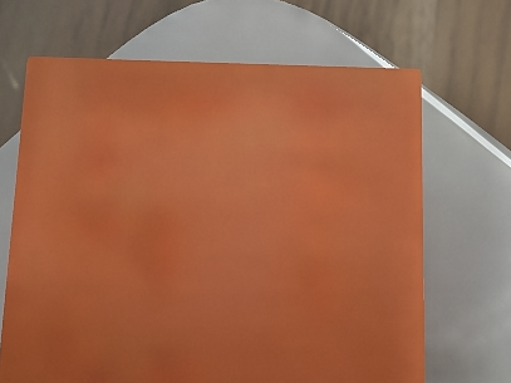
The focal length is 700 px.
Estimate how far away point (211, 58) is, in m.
0.150
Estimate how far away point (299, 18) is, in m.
0.150
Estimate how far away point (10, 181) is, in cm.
14.6
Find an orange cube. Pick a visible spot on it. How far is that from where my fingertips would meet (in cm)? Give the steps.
Where the fingertips would meet: pixel (248, 316), depth ≈ 8.8 cm
Orange cube: pixel (161, 229), depth ≈ 9.0 cm
Forward = object depth − fingertip depth = 9.0 − 8.8 = 0.2 cm
Right of the fingertips ≈ -1.1 cm
Down from the fingertips ≈ -1.1 cm
Straight-line distance = √(forward² + right² + down²) = √(0.2² + (-1.1)² + (-1.1)²) = 1.6 cm
